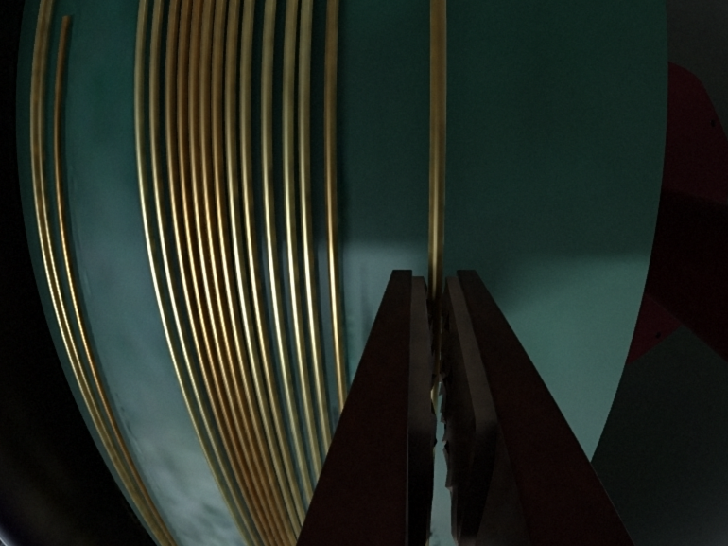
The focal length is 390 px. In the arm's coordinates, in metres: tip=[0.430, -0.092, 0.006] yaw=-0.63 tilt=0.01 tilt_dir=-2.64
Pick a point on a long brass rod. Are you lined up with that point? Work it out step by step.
Long brass rod: pixel (73, 335)
Spot straight below the gripper: (430, 294)
Offset right in the picture ≈ -0.116 m
Offset up in the picture ≈ -0.018 m
Picture right, in the arm's axes = (cos(yaw), sin(yaw)) = (cos(-0.63), sin(-0.63)) = (0.808, -0.589)
Picture up, in the arm's axes = (-sin(yaw), cos(yaw)) = (0.589, 0.808)
Move = offset right · picture right + offset up · picture up = -0.116 · (0.808, -0.589) + (-0.018) · (0.589, 0.808) = (-0.104, 0.054) m
Goal = tip + move = (0.430, -0.092) + (-0.104, 0.054) = (0.326, -0.038) m
Distance to move = √((-0.104)² + 0.054²) = 0.117 m
Lined up (within 0.02 m)? 0.117 ≥ 0.02, so no
